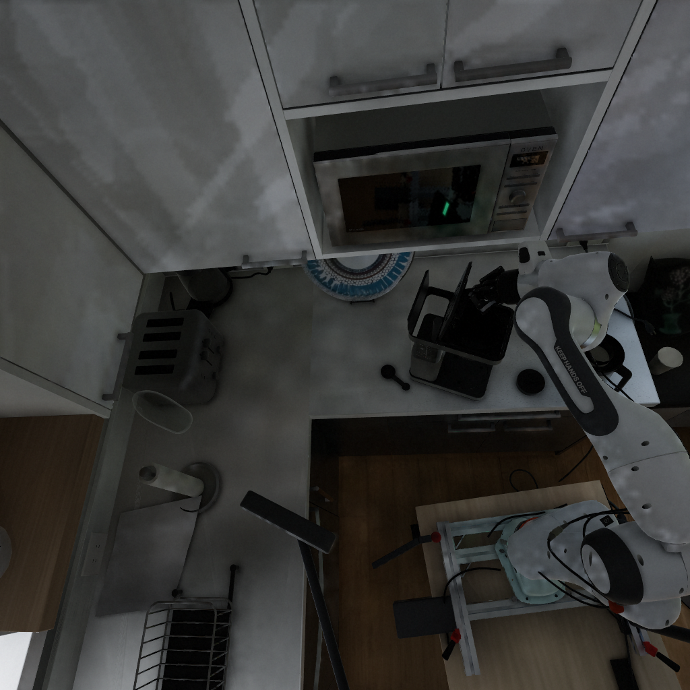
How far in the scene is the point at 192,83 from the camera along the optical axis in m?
0.697

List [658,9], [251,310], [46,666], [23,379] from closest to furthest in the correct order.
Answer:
[658,9]
[23,379]
[46,666]
[251,310]

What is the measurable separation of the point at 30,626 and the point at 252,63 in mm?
1086

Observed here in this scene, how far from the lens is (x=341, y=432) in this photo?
5.703 feet

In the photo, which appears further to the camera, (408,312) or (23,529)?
(408,312)

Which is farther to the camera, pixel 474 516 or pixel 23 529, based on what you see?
pixel 474 516

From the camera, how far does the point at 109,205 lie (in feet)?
3.095

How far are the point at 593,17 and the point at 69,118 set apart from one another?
0.871 meters

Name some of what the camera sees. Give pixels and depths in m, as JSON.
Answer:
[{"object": "dish rack", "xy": [209, 642], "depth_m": 1.172}, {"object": "clear container", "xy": [156, 406], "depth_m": 1.295}]

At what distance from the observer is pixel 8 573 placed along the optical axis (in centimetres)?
84.3

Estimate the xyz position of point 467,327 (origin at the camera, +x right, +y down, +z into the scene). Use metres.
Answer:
(0.370, -0.052, 1.267)

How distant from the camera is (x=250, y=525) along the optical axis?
132.1 centimetres

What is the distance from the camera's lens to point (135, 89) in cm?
70.7

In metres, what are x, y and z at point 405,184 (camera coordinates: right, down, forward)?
(0.129, -0.345, 0.902)

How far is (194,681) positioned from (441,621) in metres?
0.701

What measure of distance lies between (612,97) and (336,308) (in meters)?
1.071

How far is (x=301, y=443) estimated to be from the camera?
4.646 ft

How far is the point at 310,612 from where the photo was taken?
133.9cm
